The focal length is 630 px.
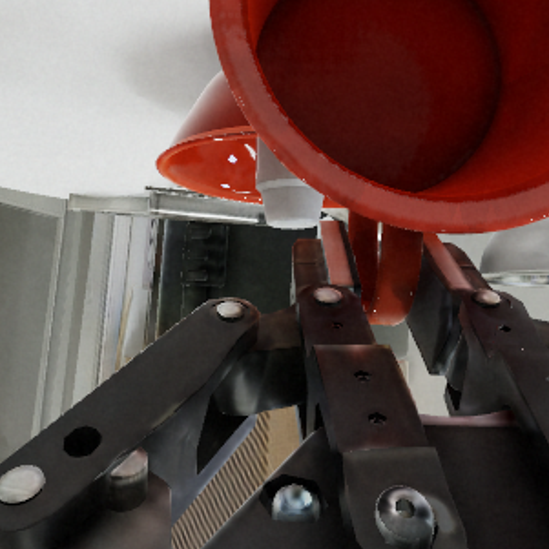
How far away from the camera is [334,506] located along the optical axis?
8.3 cm

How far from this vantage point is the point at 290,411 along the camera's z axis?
959mm

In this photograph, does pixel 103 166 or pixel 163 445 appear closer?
pixel 163 445

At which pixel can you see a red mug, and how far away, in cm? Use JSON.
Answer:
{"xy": [409, 42], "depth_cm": 18.9}

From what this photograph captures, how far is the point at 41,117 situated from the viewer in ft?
1.400

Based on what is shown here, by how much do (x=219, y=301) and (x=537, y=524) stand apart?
0.205 feet

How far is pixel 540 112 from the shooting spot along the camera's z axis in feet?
0.520

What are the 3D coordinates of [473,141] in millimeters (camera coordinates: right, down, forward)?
(61, -42, 194)

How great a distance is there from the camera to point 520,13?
170mm

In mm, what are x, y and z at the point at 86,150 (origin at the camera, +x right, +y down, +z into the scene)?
(-156, -104, 510)

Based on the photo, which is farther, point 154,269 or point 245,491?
point 154,269

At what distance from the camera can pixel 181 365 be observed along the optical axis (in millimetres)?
104

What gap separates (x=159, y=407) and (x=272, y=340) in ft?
0.098

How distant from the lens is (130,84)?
0.356 m

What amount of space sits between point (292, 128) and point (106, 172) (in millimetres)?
504

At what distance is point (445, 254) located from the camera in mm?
146

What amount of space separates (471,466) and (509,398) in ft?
0.047

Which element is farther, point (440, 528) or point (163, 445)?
point (163, 445)
